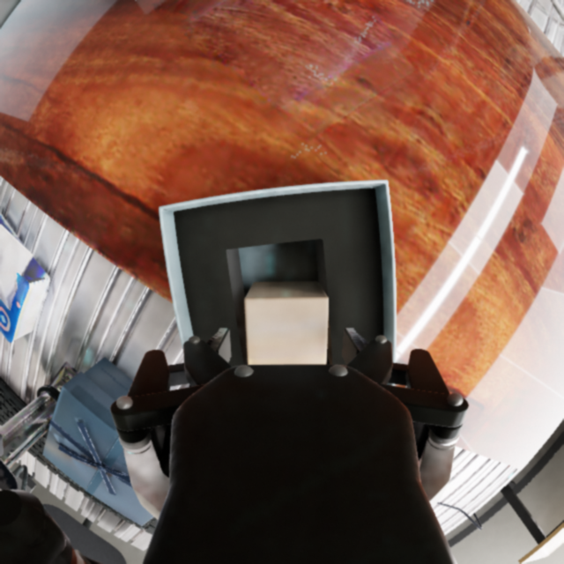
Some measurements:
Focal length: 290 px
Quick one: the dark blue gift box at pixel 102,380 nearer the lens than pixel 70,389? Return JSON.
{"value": false}
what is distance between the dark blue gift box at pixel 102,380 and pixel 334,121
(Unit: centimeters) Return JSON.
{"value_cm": 33.0}
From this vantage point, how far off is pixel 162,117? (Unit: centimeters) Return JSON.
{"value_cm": 22.0}
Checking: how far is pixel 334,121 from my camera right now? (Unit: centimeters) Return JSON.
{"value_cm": 22.2}
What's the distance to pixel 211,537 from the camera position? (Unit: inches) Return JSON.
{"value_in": 1.3}
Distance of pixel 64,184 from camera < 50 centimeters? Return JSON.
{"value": true}
